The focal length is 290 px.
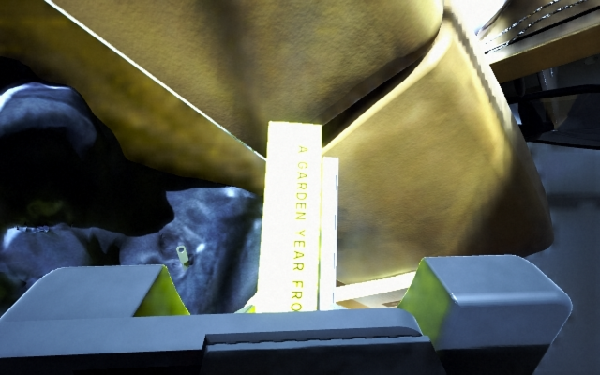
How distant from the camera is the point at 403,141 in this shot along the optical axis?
35.5cm

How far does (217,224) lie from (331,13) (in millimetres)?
246

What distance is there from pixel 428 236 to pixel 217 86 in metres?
0.42

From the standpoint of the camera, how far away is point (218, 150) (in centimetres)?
31.8

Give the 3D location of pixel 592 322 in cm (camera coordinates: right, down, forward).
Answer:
(139.3, 64.6, 139.4)

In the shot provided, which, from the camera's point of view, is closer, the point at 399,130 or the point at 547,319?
the point at 547,319

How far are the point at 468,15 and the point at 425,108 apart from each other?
40.8cm

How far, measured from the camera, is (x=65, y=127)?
0.22m

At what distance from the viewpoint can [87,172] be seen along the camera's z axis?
259 mm

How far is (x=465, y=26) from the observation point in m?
0.34

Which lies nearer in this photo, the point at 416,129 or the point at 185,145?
the point at 185,145

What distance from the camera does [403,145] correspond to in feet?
1.18

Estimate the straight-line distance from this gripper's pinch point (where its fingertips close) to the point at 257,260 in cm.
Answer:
18.5

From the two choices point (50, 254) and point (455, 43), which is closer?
point (50, 254)

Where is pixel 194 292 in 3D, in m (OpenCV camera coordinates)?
(-0.115, 0.115, 0.318)

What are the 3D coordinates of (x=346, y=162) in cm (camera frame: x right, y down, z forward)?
(6.0, -3.2, 38.0)

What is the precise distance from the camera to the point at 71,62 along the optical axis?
23.1 centimetres

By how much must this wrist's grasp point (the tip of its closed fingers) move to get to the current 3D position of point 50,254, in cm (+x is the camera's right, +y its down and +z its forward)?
(-19.2, -1.1, 7.7)

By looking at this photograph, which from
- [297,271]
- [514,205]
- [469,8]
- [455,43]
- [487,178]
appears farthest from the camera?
[469,8]

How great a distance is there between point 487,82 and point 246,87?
297mm

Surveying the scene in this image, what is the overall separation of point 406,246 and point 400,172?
202mm

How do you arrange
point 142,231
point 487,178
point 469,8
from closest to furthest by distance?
1. point 142,231
2. point 487,178
3. point 469,8

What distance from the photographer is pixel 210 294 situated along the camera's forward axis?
321 millimetres

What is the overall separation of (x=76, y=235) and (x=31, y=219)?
0.111ft

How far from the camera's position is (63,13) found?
19.3cm

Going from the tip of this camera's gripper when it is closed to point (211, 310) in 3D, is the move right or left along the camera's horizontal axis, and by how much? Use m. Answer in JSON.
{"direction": "left", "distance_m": 0.088}

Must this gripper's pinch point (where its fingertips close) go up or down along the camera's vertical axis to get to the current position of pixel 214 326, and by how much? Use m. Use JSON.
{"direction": "up", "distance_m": 0.046}
